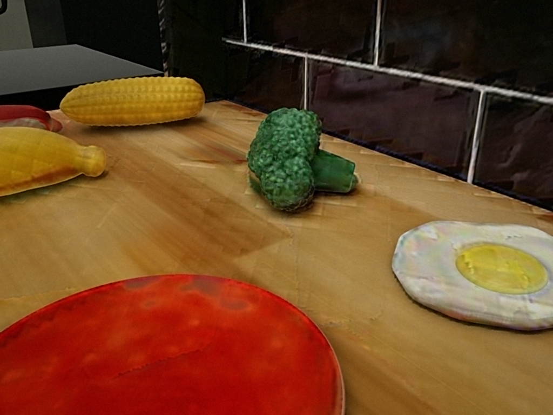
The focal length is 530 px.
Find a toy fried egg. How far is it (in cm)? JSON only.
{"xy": [436, 277], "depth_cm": 17.8}
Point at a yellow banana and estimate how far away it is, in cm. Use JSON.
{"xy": [60, 160], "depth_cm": 25.8}
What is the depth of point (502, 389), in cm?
14.0
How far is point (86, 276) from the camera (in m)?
0.191
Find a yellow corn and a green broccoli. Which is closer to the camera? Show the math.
Yellow corn: pixel (88, 105), depth ≈ 34.0 cm
Green broccoli: pixel (285, 140), depth ≈ 23.2 cm
Compare the depths: 23.2 < 34.0
Answer: green broccoli
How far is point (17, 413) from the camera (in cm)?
13.0
